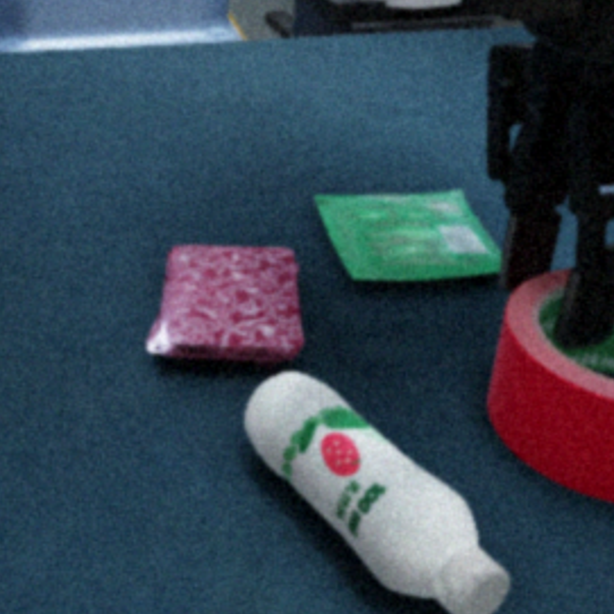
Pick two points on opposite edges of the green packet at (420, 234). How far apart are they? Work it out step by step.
True size ≈ 8.8 cm
Edge pixels: (330, 239), (487, 232)
Size in pixels = √((487 - 330)² + (239 - 232)²) = 157 px
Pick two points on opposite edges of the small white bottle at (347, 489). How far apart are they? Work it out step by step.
True size ≈ 3.4 cm
Edge pixels: (324, 518), (388, 441)
Size in pixels = √((388 - 324)² + (518 - 441)²) = 100 px
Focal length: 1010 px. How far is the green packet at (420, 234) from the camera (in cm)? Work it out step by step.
Distance from the camera = focal length × true size / size in pixels = 1010 × 8.8 / 157 = 56.6 cm
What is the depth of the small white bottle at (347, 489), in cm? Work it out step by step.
Distance from the camera = focal length × true size / size in pixels = 1010 × 3.4 / 100 = 34.3 cm
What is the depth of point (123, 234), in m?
0.54
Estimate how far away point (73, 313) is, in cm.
47.2
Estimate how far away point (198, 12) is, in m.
0.96
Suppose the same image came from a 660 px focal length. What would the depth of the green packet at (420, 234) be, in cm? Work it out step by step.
Distance from the camera = focal length × true size / size in pixels = 660 × 8.8 / 157 = 37.0 cm
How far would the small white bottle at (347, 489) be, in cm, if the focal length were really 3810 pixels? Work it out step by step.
Distance from the camera = focal length × true size / size in pixels = 3810 × 3.4 / 100 = 129.5 cm
